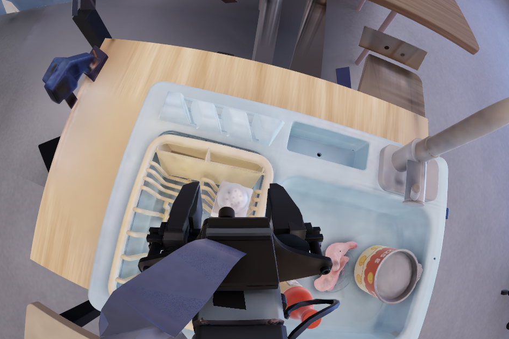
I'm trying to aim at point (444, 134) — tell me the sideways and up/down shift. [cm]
right 17.9 cm, then up 5.0 cm
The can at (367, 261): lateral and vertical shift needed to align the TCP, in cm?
right 15.9 cm, then down 12.0 cm
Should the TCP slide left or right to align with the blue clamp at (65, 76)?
left
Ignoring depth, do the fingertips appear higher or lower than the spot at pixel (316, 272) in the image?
higher
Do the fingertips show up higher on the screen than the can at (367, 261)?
yes
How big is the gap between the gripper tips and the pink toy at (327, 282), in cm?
around 17.9 cm
